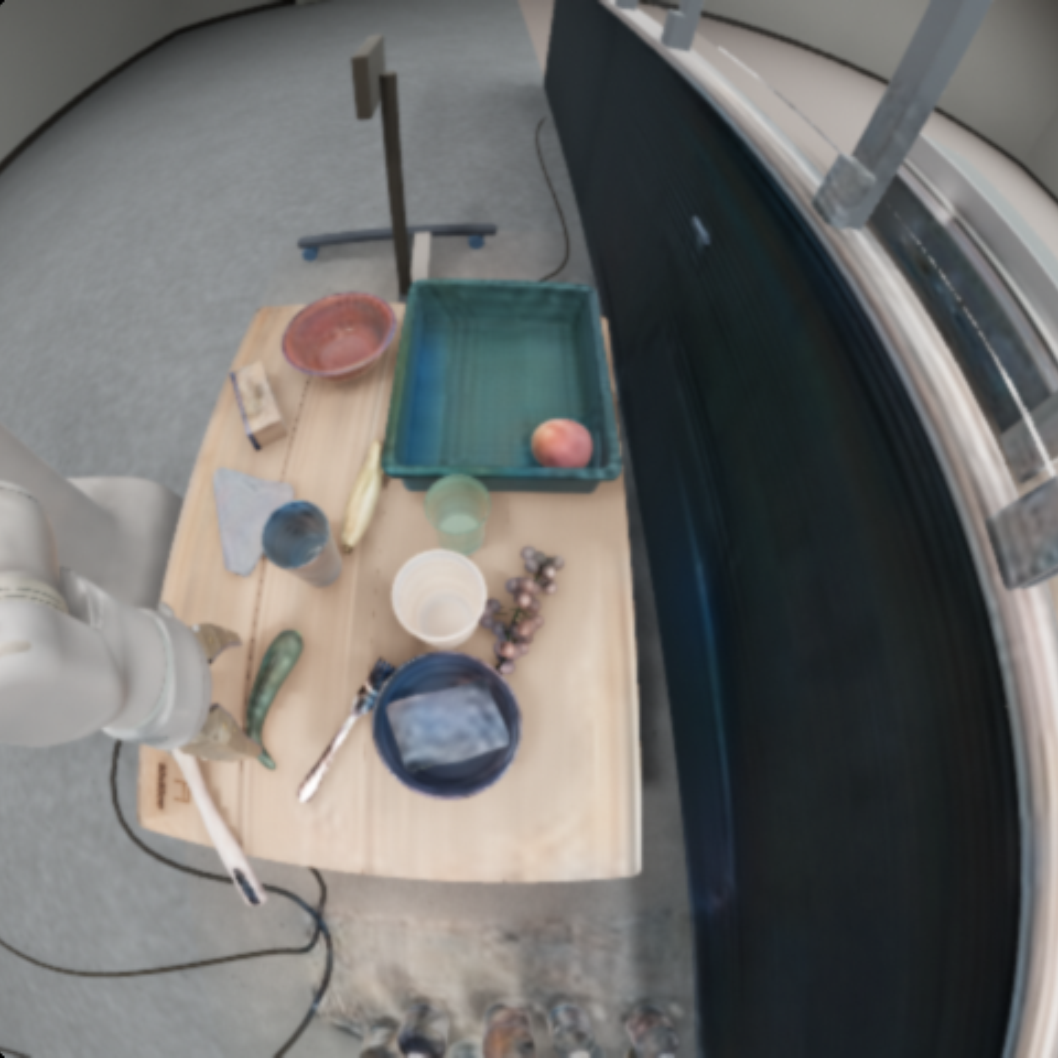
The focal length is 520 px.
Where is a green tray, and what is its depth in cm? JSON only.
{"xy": [455, 329], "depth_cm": 73.9}
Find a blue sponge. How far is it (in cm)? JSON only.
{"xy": [417, 717], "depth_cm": 46.3}
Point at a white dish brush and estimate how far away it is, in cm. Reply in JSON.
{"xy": [186, 761], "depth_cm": 43.3}
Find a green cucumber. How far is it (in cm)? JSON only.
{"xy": [278, 662], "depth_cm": 49.3}
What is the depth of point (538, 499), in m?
0.64
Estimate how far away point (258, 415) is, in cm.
60.4
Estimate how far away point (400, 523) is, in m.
0.61
